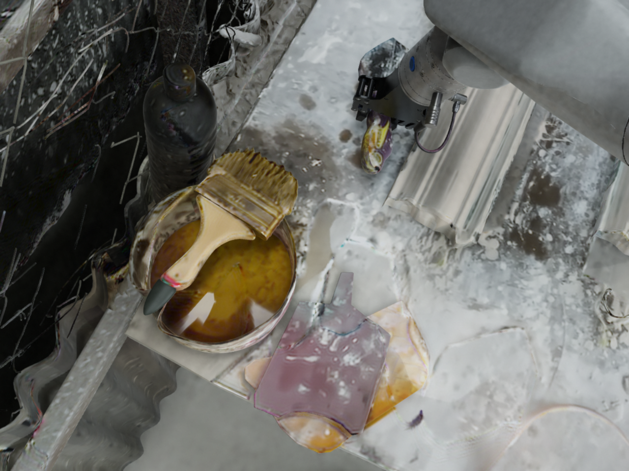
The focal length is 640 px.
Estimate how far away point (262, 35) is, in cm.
86.8
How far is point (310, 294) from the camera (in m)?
0.685
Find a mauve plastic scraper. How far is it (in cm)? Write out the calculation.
Position in the image: (347, 362)
Edges: (308, 412), (353, 273)
Apparent size = √((353 − 308)² + (412 − 273)²) = 146 px
Actual size ≈ 15.2 cm
Distance from the camera = focal length × actual size ÷ apparent size = 640 × 15.2 ÷ 146 = 66.6 cm
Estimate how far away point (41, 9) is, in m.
0.685
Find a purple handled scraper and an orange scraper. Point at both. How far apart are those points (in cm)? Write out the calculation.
Purple handled scraper: pixel (374, 150), depth ≈ 69.7 cm
Orange scraper: pixel (395, 319), depth ≈ 67.7 cm
Offset across the image ≈ 18.1 cm
Depth offset = 69.7 − 67.7 = 2.0 cm
Straight-line distance = √(offset across the image² + depth offset²) = √(18.1² + 2.0²) = 18.2 cm
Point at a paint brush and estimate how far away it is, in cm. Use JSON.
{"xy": [258, 201], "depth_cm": 62.6}
